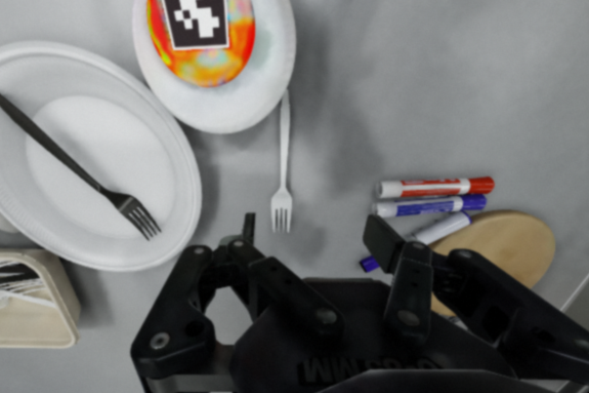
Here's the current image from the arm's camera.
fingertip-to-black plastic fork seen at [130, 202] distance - 8.2 inches
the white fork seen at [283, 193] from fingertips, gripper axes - left by 0.5 inches / down by 0.5 inches / forward by 3.6 inches
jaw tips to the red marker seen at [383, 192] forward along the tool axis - 3.4 inches
